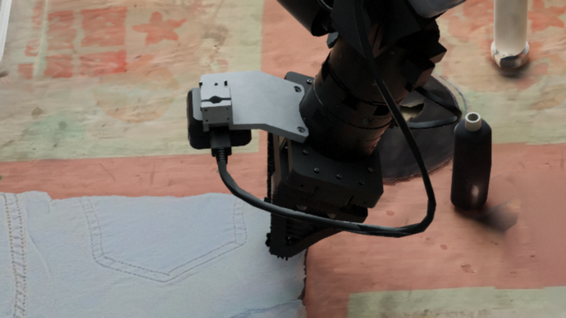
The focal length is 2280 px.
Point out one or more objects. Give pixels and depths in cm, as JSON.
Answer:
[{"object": "white cylinder", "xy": [516, 15], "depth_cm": 167.9}]

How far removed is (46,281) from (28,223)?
2.31 inches

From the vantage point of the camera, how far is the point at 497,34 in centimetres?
170.0

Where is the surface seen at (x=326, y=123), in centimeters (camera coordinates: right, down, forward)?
(2.9, -2.3, 148.6)

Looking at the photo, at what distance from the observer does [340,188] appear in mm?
1488

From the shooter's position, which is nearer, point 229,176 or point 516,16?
point 229,176

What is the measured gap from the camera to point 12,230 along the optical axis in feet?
5.317

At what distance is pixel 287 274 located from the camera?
1576 millimetres

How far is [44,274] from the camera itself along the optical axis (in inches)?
62.55

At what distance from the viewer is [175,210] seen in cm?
162.5

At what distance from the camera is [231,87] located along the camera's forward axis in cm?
151.3

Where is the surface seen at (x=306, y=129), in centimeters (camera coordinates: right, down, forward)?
(1.5, -2.0, 149.8)

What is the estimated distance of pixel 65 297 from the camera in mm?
1573

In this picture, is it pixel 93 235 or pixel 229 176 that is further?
pixel 93 235

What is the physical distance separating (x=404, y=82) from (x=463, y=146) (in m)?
0.125

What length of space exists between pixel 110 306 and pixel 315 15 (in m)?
0.258

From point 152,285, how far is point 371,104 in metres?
0.220
